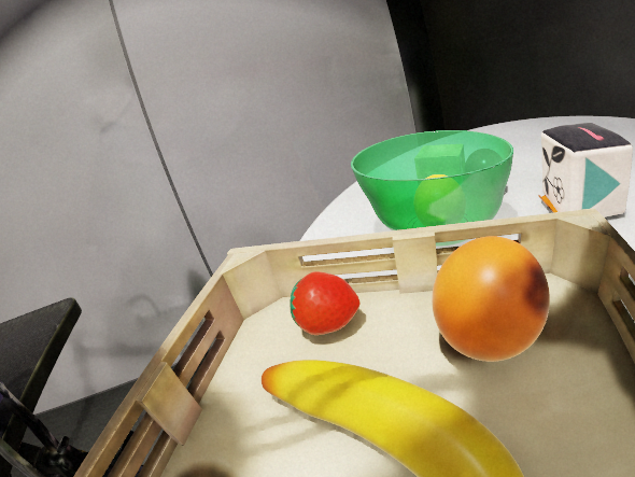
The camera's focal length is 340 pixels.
<question>How far from the camera would you say the spot at (x=96, y=265) is? Tell me briefly.</question>
<answer>Depth: 103.4 cm.</answer>
<question>How far from the camera would you say the yellow banana at (x=476, y=459) is? Tell me briefly.</question>
<answer>Depth: 10.1 cm.</answer>
<question>How far from the camera would you say the small red fruit at (x=319, y=313) is? Tell me briefly.</question>
<answer>Depth: 21.5 cm.</answer>
